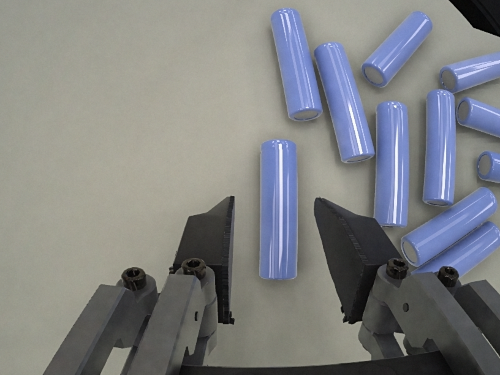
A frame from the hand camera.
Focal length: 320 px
[request] How far into the scene is the light blue battery at <278, 234>, counting from the camera?
[reply] Approx. 0.143 m.
[request] Width across the light blue battery at <278, 234>, please.
[reply] Approx. 0.017 m.
[request] What would the light blue battery at <278, 234> measure tip to tip?
[reply] Approx. 0.065 m.
